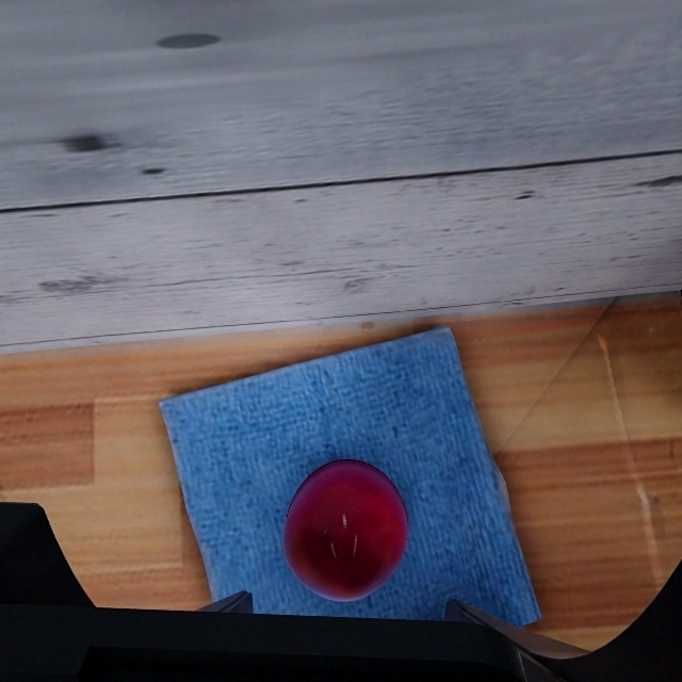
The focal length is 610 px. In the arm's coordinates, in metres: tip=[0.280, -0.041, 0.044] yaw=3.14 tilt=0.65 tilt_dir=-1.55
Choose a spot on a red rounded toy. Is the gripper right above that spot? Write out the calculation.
Red rounded toy: at (351, 515)
Going straight down, the gripper lands at: (348, 597)
Gap right in the picture ≈ 0.000 m
Gap up in the picture ≈ 0.023 m
Picture right, in the arm's axes = (cos(yaw), sin(yaw)) = (cos(3.14), sin(3.14)) = (-1.000, 0.002)
Picture up, in the arm's axes = (-sin(yaw), cos(yaw)) = (-0.002, -1.000)
Move = gap right · picture right + gap up · picture up = 0.000 · (-1.000, 0.002) + 0.023 · (-0.002, -1.000) = (0.000, -0.023) m
Goal = tip + move = (0.280, -0.041) + (0.000, -0.023) = (0.280, -0.064) m
Length of the move = √(0.000² + (-0.023)²) = 0.023 m
Lined up (within 0.02 m)? 0.023 ≥ 0.02, so no
